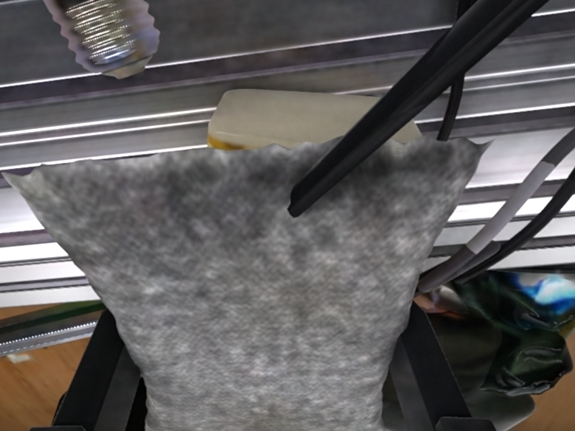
Q: Is the spot at pixel x=72, y=361 at a shallower depth than the spot at pixel x=547, y=63?
A: no
Q: Which one is farther, camera-wise: the spot at pixel x=571, y=183 or the spot at pixel x=384, y=326?
A: the spot at pixel x=571, y=183
Q: Can you see whether the spot at pixel x=1, y=209 or the spot at pixel x=264, y=355 is farther from the camera?
A: the spot at pixel x=1, y=209
